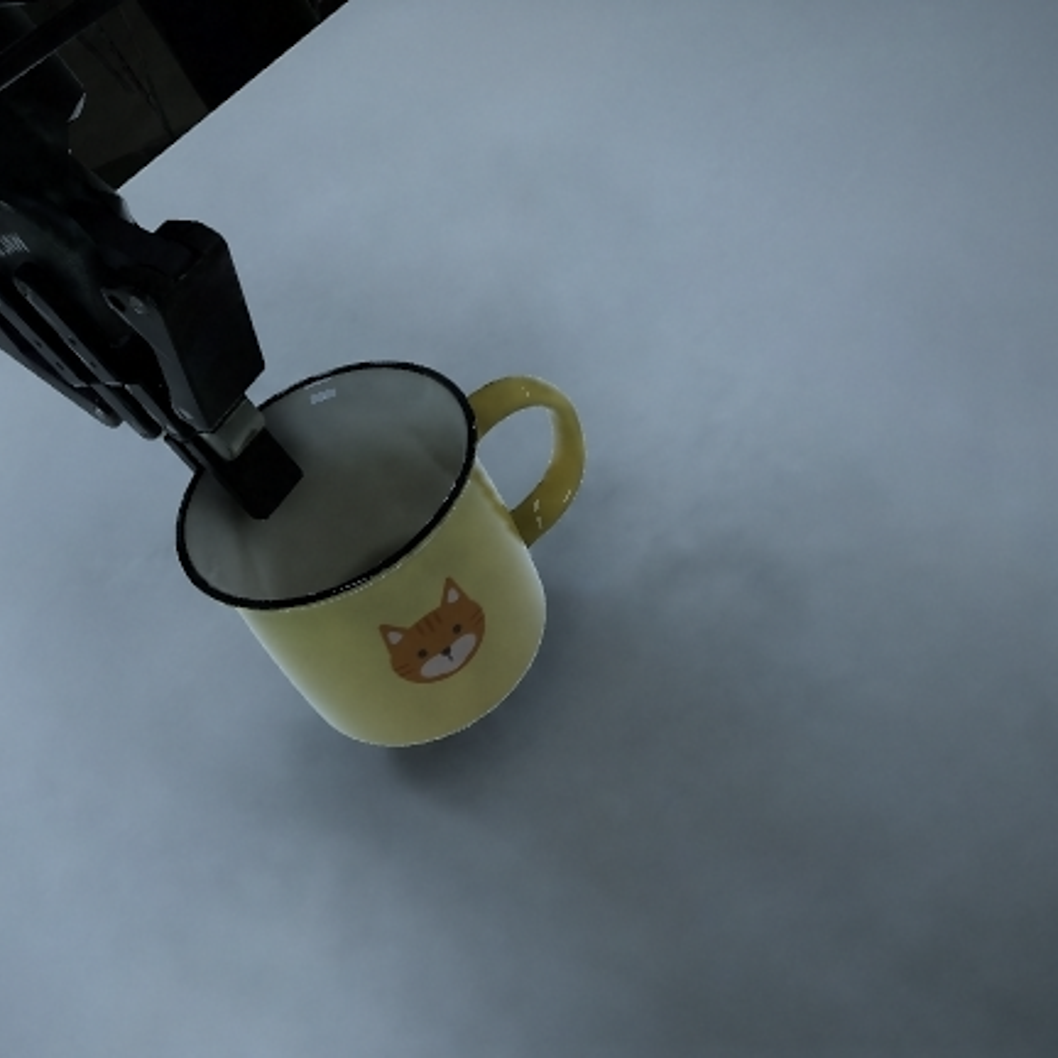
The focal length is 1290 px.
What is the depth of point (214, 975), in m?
0.41
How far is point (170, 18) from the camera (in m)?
1.74
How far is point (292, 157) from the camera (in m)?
0.78
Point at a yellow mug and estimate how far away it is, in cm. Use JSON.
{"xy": [388, 611], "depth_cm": 35.8}
